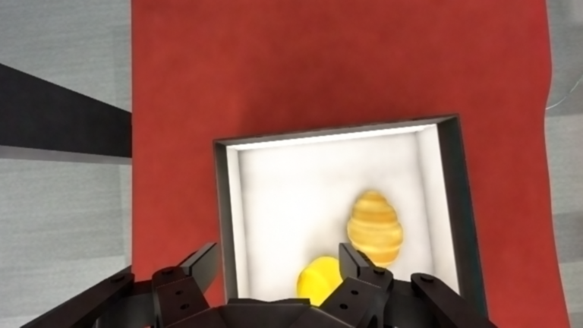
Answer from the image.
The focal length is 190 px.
Prompt: So is the spot at [298, 127] closer to the fingertips, or the golden croissant? Return JSON.
Response: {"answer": "golden croissant"}

Prompt: How far away does the spot at [133, 168] sit from the point where this was shot in cm? Return JSON.
Response: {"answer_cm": 26.7}

Prompt: What is the Euclidean distance from the gripper fingertips to the spot at [539, 250] in cm? Return JSON.
Response: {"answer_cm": 36.1}

